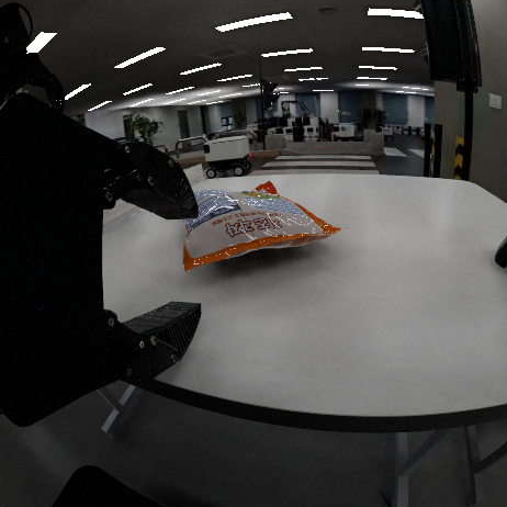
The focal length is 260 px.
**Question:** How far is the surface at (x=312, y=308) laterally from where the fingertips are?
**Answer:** right by 9 centimeters

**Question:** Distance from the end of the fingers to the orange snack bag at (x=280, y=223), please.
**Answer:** 10 centimeters

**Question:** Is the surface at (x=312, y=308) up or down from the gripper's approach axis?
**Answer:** down

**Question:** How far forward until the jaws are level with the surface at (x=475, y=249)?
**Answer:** 10 centimeters

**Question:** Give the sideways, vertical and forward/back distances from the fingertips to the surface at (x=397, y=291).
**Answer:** right by 17 centimeters, down by 3 centimeters and forward by 4 centimeters

